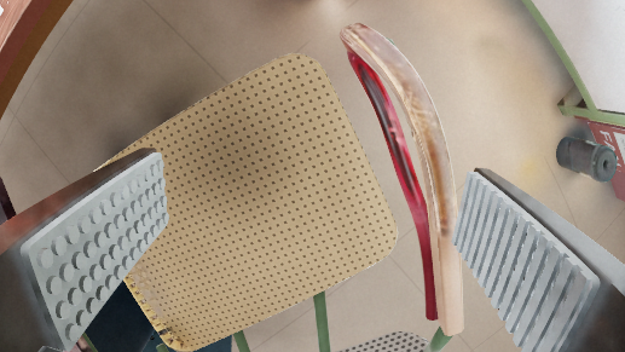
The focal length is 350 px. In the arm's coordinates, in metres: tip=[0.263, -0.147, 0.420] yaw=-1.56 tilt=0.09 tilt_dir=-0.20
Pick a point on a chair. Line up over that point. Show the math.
Chair: at (284, 214)
Where the gripper would land: (308, 114)
Offset right in the picture ≈ -0.027 m
Offset up in the picture ≈ -0.143 m
Picture right, in the arm's axes = (cos(yaw), sin(yaw)) = (cos(-1.56), sin(-1.56)) = (0.011, -1.000)
Picture up, in the arm's axes = (-sin(yaw), cos(yaw)) = (1.000, 0.011)
Move = offset right × picture right + offset up × picture up = -0.027 × (0.011, -1.000) + (-0.143) × (1.000, 0.011) = (-0.143, 0.025) m
New position = tip + move = (0.263, -0.147) + (-0.143, 0.025) = (0.120, -0.122) m
Length of the move = √((-0.143)² + 0.025²) = 0.145 m
Already lined up (within 0.02 m)? 0.145 ≥ 0.02, so no
